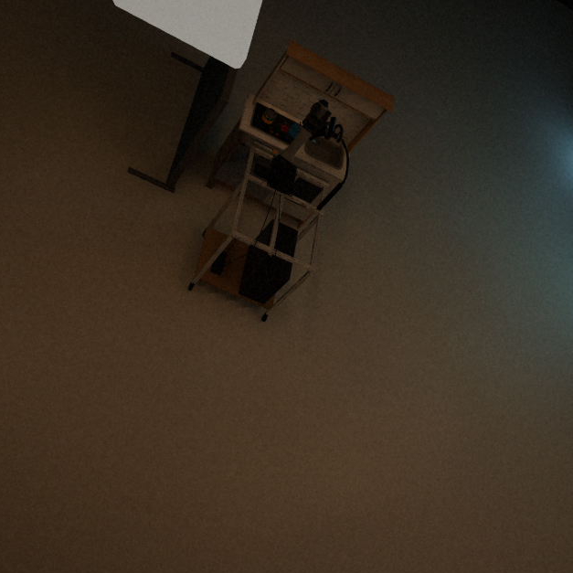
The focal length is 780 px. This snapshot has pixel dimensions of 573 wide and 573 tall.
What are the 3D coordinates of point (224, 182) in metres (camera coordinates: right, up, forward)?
(-0.362, 0.607, 4.532)

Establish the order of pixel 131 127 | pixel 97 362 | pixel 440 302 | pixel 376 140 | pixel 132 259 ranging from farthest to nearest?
pixel 376 140
pixel 440 302
pixel 131 127
pixel 132 259
pixel 97 362

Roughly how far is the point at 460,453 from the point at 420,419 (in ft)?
1.006

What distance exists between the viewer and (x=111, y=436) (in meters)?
3.520

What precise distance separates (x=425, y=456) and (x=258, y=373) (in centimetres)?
108.3

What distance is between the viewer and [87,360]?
3.637 meters

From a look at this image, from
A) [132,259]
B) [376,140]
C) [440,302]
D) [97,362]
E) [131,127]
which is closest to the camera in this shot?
[97,362]

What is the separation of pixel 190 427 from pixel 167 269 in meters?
0.866

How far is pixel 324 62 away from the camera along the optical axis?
398.5 cm

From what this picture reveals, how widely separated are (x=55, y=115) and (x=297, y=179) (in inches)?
53.62

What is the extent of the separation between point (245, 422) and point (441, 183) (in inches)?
101.93

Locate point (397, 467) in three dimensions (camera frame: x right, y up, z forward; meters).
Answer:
(0.604, -0.980, 4.211)

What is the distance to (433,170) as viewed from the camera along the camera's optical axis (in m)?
5.621

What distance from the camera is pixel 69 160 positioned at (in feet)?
13.537

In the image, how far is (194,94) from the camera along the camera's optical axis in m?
4.808

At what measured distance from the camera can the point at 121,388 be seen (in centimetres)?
365.2

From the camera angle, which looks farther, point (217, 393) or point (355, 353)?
point (355, 353)

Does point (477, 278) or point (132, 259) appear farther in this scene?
point (477, 278)

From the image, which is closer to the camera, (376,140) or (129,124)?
(129,124)

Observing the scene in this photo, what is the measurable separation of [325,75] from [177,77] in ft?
4.098

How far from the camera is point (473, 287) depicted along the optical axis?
17.131ft

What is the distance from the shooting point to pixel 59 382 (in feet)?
11.560

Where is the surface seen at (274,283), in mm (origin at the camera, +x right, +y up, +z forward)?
(-61, 14, 4010)
